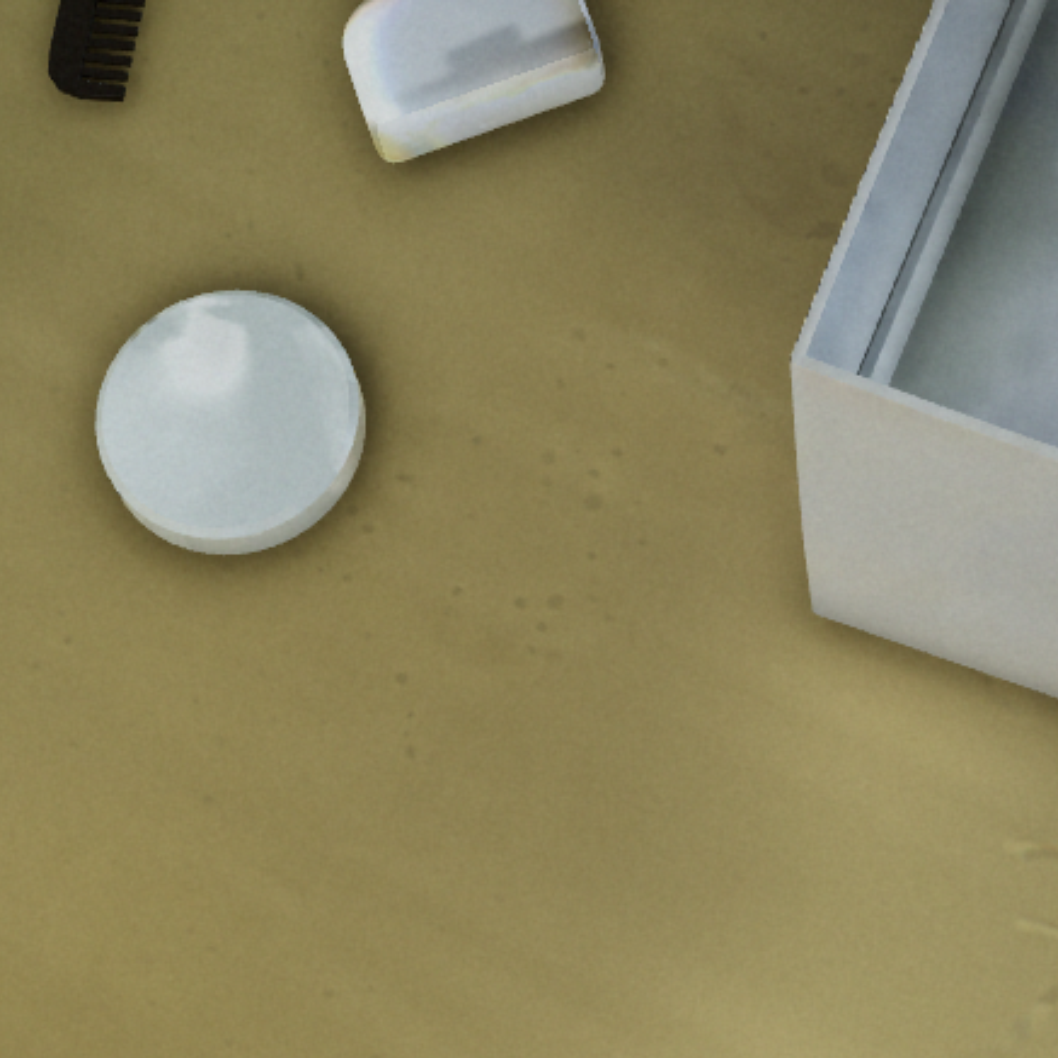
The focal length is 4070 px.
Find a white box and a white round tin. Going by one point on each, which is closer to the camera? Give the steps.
White box: pixel (887, 526), depth ≈ 86.7 cm
White round tin: pixel (233, 395), depth ≈ 97.3 cm
Comparison: 86.7 < 97.3
Closer: white box
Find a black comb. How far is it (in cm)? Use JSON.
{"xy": [71, 52], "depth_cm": 102.4}
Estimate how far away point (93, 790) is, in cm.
96.5
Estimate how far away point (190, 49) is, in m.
1.022
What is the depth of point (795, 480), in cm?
95.6
